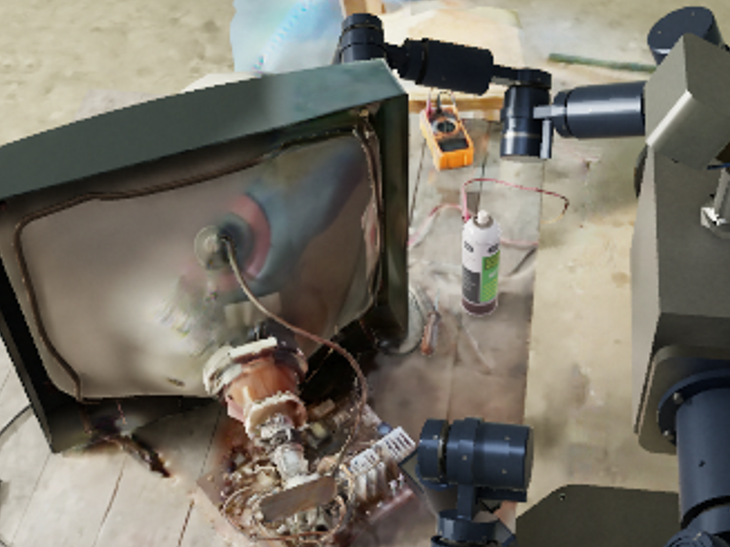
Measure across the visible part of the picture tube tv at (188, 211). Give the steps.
Real size ≈ 37.8 cm
Opposite edges: (165, 96), (229, 415)
Size in the image = sqrt((229 - 165)^2 + (415 - 96)^2) = 325 px
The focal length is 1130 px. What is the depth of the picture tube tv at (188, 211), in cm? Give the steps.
Distance = focal length * real size / size in the image = 1130 * 37.8 / 325 = 131.4 cm
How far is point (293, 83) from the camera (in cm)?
134.5
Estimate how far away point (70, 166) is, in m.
1.240
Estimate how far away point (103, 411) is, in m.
1.592
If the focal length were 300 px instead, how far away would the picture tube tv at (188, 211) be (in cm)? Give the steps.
Distance = focal length * real size / size in the image = 300 * 37.8 / 325 = 34.9 cm
